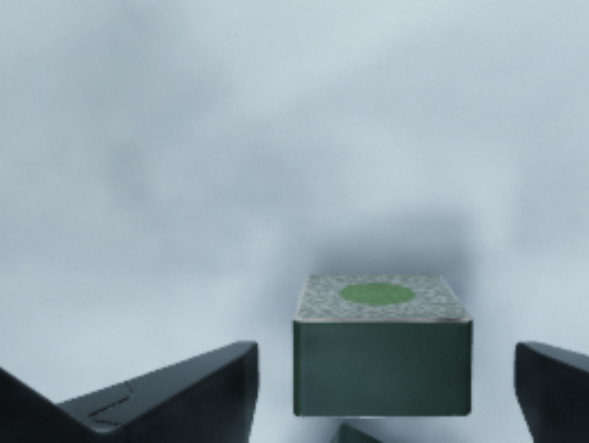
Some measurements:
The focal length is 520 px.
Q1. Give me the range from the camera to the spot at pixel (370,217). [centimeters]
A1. 14.3 centimeters

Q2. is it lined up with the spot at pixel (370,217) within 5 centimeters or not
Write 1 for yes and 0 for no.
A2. 1

